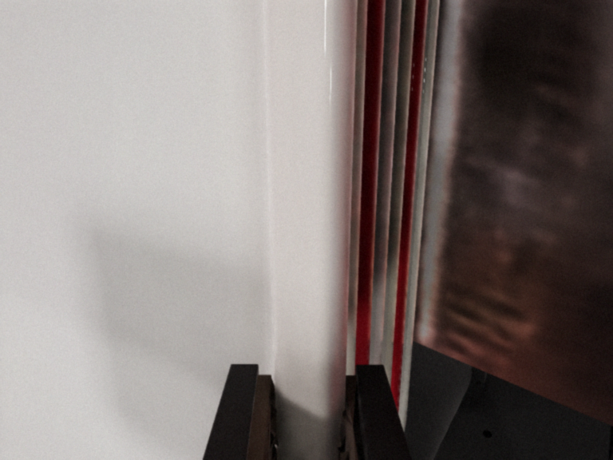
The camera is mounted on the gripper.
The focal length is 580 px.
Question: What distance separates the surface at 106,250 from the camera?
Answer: ~12.0 cm.

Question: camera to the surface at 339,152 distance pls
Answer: ~6.5 cm.

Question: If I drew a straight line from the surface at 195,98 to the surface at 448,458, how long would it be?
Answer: ~87.5 cm.

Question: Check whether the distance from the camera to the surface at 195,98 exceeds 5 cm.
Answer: Yes.

